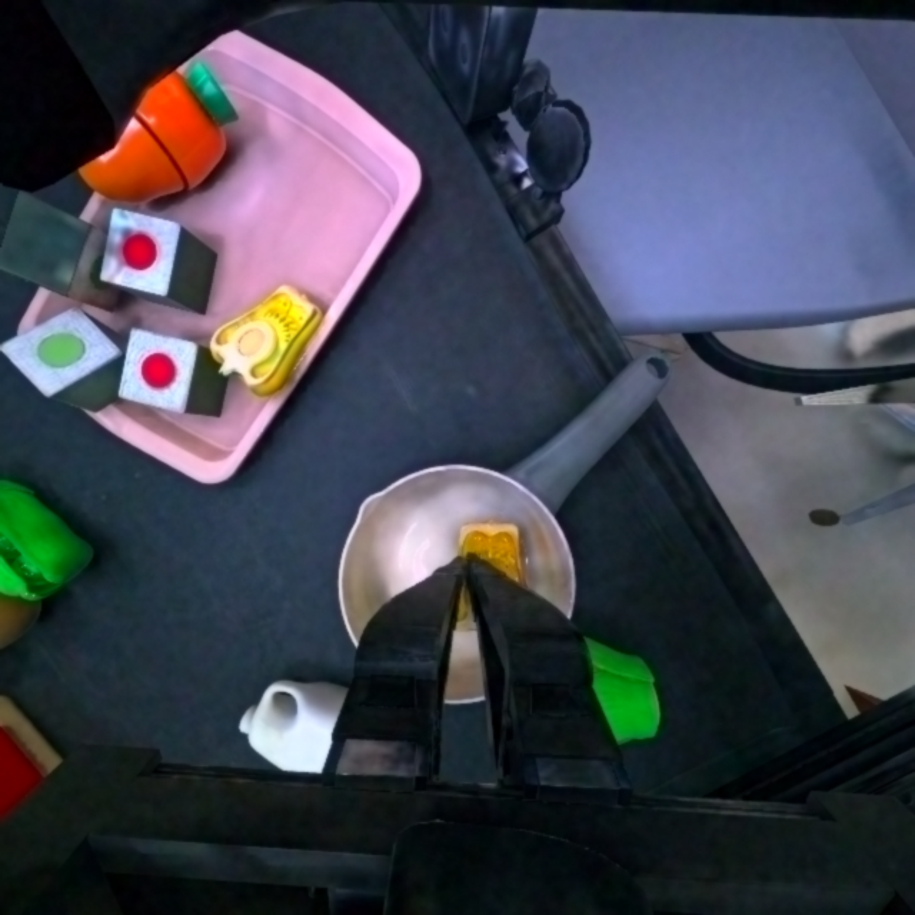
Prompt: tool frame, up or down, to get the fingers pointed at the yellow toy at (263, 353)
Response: Up

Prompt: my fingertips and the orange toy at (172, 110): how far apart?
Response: 26.0 cm

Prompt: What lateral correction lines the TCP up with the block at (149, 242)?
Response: Left: 16.3 cm

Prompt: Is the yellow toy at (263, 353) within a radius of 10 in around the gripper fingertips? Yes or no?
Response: Yes

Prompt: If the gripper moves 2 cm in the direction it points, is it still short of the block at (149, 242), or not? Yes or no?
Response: Yes

